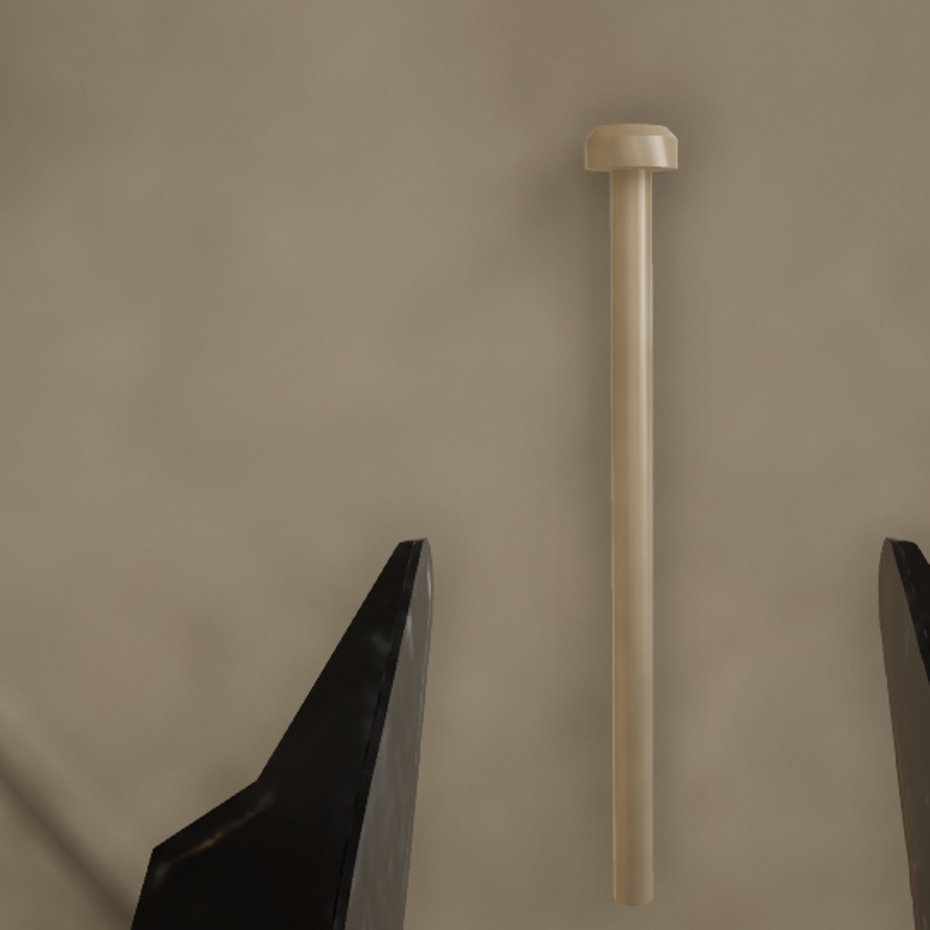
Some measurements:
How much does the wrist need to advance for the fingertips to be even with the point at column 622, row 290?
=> 2.2 centimeters
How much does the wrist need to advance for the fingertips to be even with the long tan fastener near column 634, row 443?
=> 1.5 centimeters
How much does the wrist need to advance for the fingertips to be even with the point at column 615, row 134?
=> 2.8 centimeters
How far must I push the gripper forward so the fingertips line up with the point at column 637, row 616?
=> 0.6 centimeters
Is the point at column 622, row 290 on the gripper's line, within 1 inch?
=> yes
